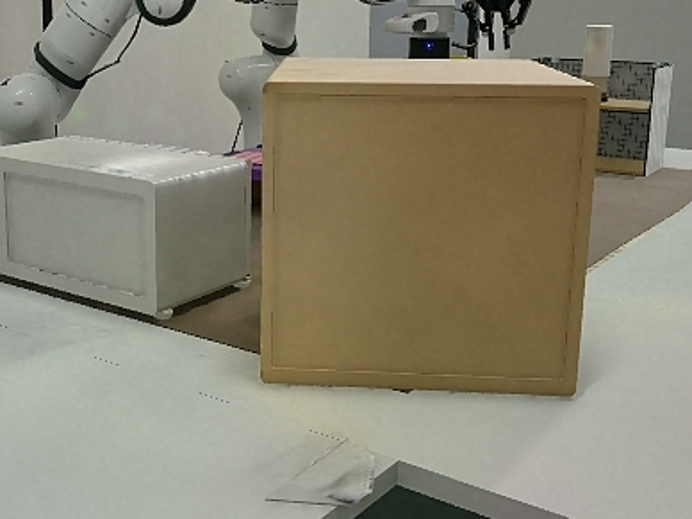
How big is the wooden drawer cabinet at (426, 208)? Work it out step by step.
Real span ≈ 38.7 cm
Edges: (418, 390), (433, 58)
Apparent span = √((433 − 418)² + (390 − 58)²) = 332 px
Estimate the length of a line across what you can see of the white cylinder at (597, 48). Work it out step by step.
Real span ≈ 11.8 cm
Edges: (595, 76), (599, 25)
Apparent span = √((599 − 595)² + (76 − 25)²) = 51 px
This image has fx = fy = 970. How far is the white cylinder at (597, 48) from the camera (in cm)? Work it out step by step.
Distance = focal length × real span / apparent span = 970 × 11.8 / 51 = 224.4 cm
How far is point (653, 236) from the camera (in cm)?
169.7
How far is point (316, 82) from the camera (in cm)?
97.9
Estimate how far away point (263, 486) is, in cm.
84.4
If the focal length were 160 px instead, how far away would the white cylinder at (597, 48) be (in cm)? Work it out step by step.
Distance = focal length × real span / apparent span = 160 × 11.8 / 51 = 37.0 cm
